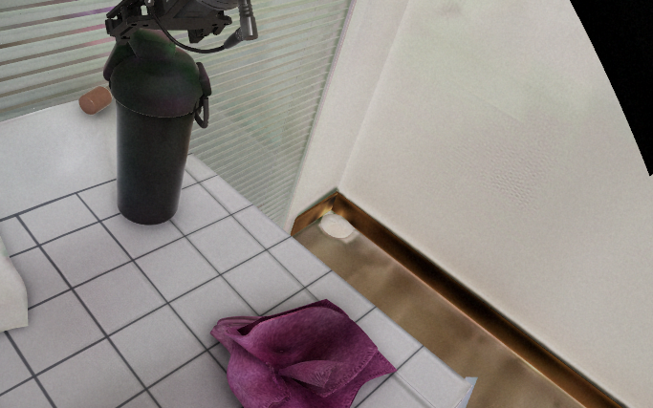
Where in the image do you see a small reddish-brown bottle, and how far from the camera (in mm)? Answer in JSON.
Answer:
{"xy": [93, 105], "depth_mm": 753}

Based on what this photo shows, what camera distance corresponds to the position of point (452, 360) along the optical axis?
1599 millimetres

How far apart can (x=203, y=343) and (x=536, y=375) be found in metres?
1.354

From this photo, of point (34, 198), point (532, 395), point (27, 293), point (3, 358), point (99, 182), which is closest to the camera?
point (3, 358)

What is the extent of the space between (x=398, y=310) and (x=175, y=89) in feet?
4.184

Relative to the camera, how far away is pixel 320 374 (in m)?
0.514

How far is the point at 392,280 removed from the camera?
5.786 ft

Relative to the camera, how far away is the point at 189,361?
540 millimetres

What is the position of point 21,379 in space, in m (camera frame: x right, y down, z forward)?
(-0.264, 0.152, 0.483)

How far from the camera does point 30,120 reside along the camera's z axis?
727 mm

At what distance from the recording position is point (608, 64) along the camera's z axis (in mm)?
16

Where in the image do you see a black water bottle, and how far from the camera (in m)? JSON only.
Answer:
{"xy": [141, 161], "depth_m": 0.581}

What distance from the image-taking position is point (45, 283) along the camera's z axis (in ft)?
1.834

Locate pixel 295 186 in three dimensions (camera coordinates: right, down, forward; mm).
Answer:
(-87, -49, 1605)

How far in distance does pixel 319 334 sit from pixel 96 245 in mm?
262

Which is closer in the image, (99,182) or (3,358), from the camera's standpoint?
(3,358)

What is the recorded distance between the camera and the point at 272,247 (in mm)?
679

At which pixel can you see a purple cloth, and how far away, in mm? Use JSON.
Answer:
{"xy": [268, 379], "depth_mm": 530}

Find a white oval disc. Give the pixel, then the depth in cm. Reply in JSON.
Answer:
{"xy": [337, 230], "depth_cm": 184.0}

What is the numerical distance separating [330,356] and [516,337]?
49.16 inches

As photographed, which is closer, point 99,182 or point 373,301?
point 99,182
